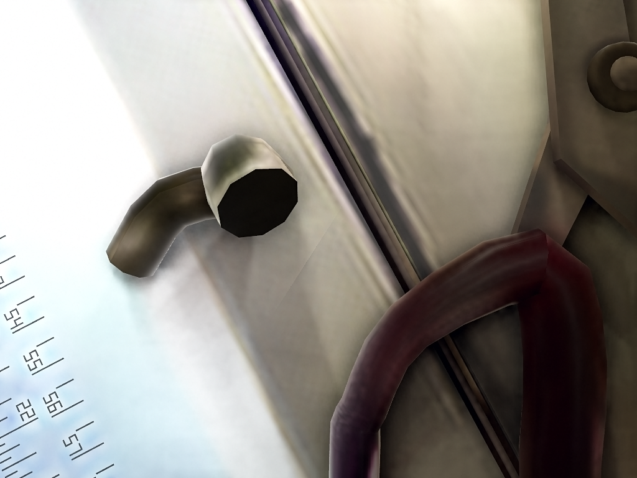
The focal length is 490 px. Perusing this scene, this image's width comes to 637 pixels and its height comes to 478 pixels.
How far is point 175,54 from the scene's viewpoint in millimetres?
115

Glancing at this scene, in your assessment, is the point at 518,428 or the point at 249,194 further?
the point at 518,428

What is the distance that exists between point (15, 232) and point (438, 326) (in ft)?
0.313

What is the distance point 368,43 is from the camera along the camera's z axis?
114mm

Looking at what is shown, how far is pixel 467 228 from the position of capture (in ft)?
0.363

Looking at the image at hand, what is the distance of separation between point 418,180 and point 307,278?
33mm

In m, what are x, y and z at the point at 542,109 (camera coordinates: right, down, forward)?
(0.051, -0.030, 0.113)

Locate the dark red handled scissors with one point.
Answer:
(573, 62)

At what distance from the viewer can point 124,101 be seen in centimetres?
11.4

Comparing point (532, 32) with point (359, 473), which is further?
point (532, 32)

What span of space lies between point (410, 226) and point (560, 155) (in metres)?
0.034

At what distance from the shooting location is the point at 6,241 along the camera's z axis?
11.1cm

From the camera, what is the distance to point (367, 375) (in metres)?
0.096

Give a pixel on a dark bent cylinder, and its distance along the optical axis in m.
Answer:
(251, 191), 0.083 m

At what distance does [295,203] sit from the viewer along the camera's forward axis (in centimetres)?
9.0

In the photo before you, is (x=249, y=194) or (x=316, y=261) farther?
(x=316, y=261)

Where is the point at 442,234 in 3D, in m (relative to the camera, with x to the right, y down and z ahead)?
(0.028, -0.001, 0.111)

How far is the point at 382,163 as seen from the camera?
112 millimetres

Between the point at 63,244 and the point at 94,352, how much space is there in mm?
25
